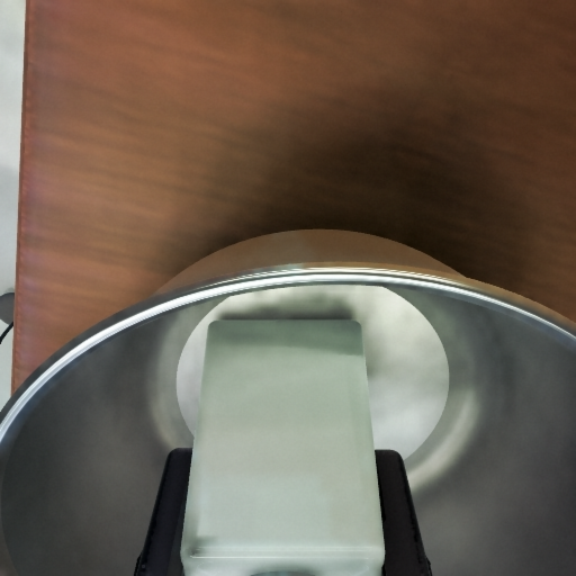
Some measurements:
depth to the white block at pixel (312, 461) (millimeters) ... 85
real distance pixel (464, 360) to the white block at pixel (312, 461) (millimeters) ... 60
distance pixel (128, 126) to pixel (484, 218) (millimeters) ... 77
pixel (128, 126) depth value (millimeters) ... 105
